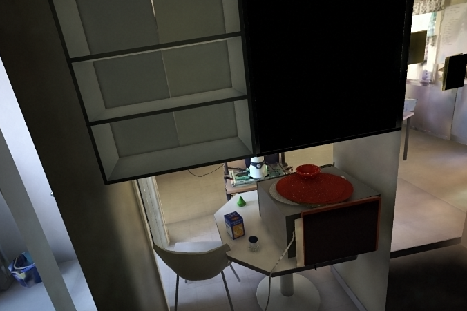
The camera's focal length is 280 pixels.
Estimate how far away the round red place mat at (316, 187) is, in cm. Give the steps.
True size ≈ 37.9 cm
Opposite edges: (276, 189), (344, 187)
Apparent size = √((344 - 276)² + (189 - 187)²) = 68 px
Depth = focal length · true size / apparent size = 280 · 37.9 / 68 = 156.1 cm
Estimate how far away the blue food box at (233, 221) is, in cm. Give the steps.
True size ≈ 16.9 cm
Opposite edges: (232, 212), (237, 238)
Apparent size = √((237 - 232)² + (238 - 212)²) = 26 px
Depth = focal length · true size / apparent size = 280 · 16.9 / 26 = 182.0 cm
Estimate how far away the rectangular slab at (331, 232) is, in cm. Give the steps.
True size ≈ 46.4 cm
Opposite edges: (295, 240), (379, 222)
Apparent size = √((379 - 295)² + (240 - 222)²) = 86 px
Depth = focal length · true size / apparent size = 280 · 46.4 / 86 = 151.1 cm
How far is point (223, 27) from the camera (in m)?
1.353
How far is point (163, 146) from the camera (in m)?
1.514
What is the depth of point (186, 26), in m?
1.332
